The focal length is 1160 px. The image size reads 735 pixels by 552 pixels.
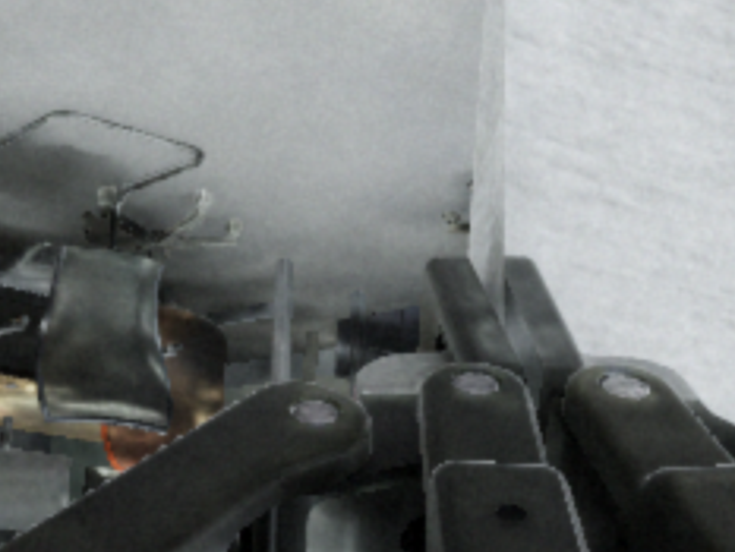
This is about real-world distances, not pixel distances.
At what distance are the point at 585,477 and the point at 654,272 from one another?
0.293ft

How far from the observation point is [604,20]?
0.731ft

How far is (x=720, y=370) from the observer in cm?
22.1

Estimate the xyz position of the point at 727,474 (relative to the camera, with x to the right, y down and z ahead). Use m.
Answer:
(0.031, 0.018, 0.109)

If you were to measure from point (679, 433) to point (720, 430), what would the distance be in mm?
15

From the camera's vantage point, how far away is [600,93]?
0.717ft

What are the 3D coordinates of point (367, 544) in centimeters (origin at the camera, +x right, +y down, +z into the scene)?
(0.0, 2.8, 12.5)

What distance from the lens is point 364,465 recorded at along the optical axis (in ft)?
0.410

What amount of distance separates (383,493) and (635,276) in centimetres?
10.1

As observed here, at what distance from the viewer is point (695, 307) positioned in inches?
8.62

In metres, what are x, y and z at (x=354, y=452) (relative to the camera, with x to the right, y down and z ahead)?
(-0.001, 0.018, 0.121)

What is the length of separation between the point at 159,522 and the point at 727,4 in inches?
7.49

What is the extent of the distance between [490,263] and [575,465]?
0.046 meters

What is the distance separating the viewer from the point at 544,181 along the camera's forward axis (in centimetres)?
20.5

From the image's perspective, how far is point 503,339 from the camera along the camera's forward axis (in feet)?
0.481

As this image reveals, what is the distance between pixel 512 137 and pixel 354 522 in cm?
9.7

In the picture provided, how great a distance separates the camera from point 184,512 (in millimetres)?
106

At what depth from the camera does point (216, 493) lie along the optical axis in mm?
109
